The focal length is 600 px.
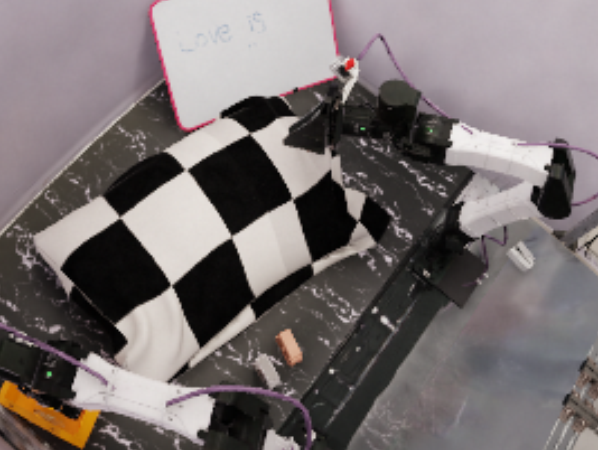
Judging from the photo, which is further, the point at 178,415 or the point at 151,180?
the point at 151,180

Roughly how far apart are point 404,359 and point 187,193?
56.0 cm

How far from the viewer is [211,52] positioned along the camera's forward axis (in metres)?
1.297

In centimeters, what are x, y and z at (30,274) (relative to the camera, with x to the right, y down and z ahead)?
(-55.3, 8.1, 114.7)

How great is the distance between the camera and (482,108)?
51.75 inches

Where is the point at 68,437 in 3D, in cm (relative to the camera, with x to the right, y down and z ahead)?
(-42.6, 35.4, 97.3)

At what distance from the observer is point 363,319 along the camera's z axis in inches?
49.07

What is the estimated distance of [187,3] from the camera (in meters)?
1.231

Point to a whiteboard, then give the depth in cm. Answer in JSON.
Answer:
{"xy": [211, 72], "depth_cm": 131.4}

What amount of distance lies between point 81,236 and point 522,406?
989 mm

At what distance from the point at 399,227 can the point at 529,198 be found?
375mm

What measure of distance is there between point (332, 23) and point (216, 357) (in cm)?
81.7

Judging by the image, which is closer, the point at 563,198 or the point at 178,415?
the point at 178,415

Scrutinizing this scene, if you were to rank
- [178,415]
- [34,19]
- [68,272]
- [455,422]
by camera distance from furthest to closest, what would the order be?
[455,422]
[68,272]
[34,19]
[178,415]

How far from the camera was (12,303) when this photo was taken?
1115 millimetres

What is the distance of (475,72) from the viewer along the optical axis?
1251 millimetres

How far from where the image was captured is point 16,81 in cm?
97.4

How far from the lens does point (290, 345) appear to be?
1.143 m
